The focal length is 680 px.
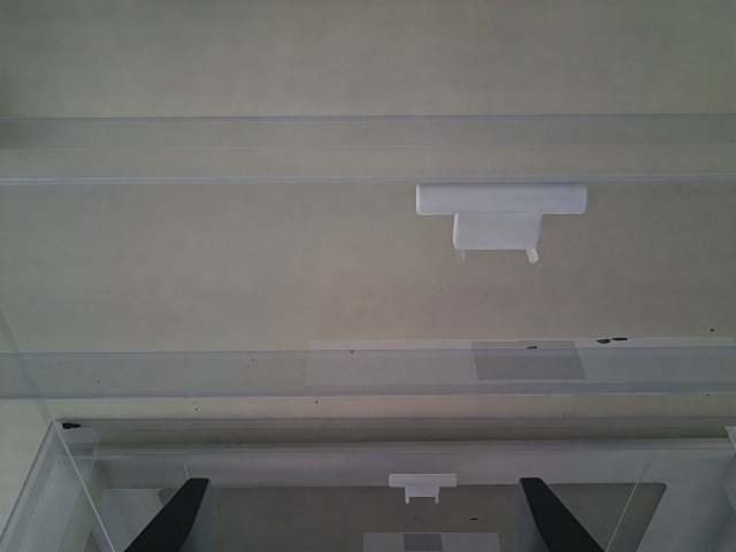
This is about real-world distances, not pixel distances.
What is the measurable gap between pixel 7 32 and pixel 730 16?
0.715 feet

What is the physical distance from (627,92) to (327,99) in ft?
0.318

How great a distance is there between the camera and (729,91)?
0.221 metres

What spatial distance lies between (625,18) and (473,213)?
0.126 m

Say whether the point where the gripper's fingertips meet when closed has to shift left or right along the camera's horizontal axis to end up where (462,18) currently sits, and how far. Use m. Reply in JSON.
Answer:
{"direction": "right", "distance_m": 0.029}

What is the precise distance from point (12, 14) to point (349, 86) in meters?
0.102

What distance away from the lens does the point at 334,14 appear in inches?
8.02

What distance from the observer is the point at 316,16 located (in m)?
0.204

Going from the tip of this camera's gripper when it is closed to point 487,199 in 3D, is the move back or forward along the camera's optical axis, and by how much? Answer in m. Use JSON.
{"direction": "back", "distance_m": 0.021}

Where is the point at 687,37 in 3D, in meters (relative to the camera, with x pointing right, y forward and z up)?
(0.098, 0.209, 0.073)

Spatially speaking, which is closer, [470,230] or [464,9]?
[470,230]

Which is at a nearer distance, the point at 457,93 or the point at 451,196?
the point at 451,196

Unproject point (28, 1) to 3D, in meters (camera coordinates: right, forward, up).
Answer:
(-0.100, 0.200, 0.080)

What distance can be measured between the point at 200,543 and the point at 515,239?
7.9 cm

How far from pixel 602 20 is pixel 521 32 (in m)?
0.024

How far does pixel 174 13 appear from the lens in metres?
0.203

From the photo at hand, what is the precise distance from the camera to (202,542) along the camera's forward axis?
125 mm

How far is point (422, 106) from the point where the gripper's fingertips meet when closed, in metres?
0.133

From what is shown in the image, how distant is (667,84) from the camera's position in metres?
0.219

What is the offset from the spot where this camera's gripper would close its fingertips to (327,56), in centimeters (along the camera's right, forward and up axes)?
(-1.2, 7.7, 11.1)

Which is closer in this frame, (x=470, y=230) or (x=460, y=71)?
(x=470, y=230)

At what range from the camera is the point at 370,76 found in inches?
8.50

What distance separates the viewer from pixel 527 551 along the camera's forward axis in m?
0.125

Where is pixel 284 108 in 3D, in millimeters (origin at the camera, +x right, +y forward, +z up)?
(-27, 223, 55)

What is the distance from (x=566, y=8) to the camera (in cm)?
20.3
